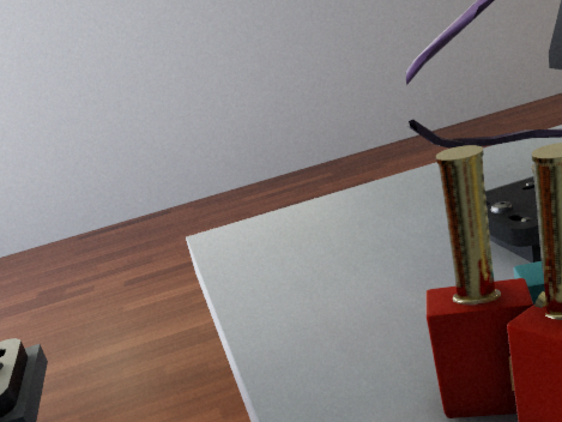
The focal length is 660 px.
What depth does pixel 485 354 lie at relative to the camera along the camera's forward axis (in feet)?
0.752

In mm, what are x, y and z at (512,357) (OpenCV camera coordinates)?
(77, 49, 215)

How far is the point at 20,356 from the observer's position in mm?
342

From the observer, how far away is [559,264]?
0.202 meters

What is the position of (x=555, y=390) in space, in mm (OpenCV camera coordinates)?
(88, 58, 205)

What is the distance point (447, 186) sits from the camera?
0.719 ft

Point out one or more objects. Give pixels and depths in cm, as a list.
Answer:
- red polish bottle (550, 393): 20.7 cm

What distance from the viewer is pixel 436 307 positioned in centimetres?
23.3

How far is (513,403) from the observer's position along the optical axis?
233 mm

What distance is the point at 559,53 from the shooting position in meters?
0.371

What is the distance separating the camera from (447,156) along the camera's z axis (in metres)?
0.218
